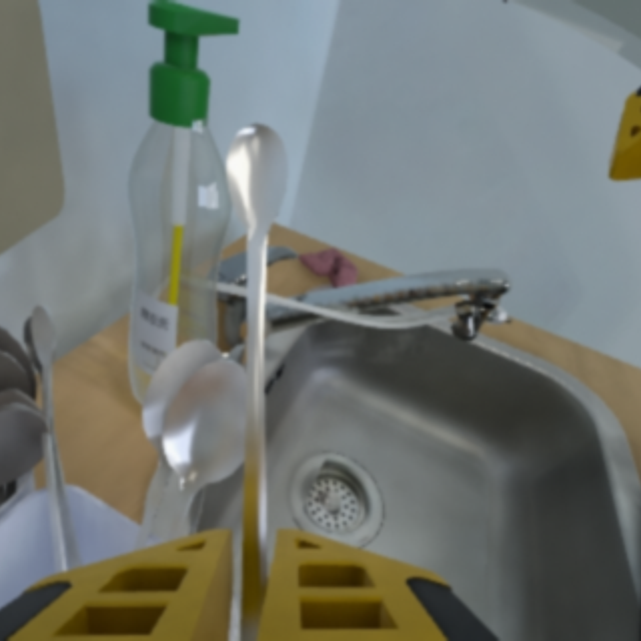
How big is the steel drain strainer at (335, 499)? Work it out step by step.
Physical span ≈ 7.3 cm
Endpoints: (310, 488), (366, 514)
Span in pixels = √((366 − 310)² + (514 − 488)²) = 62 px
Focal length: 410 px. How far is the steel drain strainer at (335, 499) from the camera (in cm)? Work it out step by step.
Distance = focal length × physical span / span in pixels = 410 × 7.3 / 62 = 48.3 cm
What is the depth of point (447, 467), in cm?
55.9
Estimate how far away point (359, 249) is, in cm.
102.6
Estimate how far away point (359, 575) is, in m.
0.07
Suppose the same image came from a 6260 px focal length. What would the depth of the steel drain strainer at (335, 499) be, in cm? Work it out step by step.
Distance = focal length × physical span / span in pixels = 6260 × 7.3 / 62 = 737.1 cm
